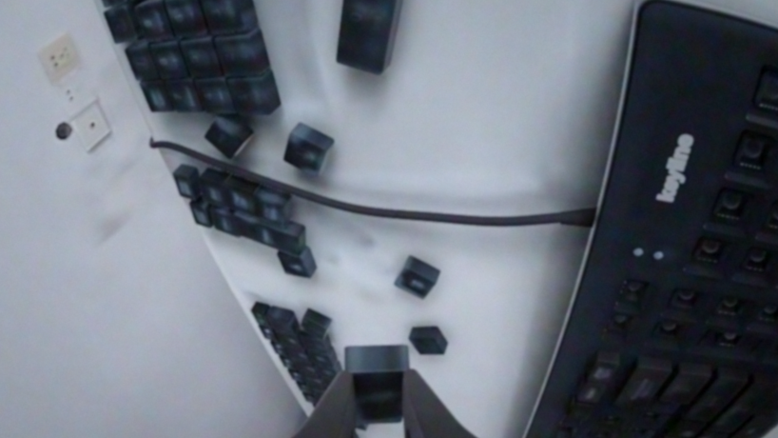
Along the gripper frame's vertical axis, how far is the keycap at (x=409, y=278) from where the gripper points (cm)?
Down by 1.8 cm.
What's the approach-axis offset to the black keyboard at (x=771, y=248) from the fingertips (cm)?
0.9 cm.
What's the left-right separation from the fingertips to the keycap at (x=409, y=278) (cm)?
Right by 1.6 cm.
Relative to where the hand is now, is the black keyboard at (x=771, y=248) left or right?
Right.
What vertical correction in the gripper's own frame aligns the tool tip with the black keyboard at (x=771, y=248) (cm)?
Up by 3.5 cm.
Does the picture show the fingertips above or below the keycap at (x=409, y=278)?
Below.
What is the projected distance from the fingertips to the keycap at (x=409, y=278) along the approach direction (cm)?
8.8 cm.
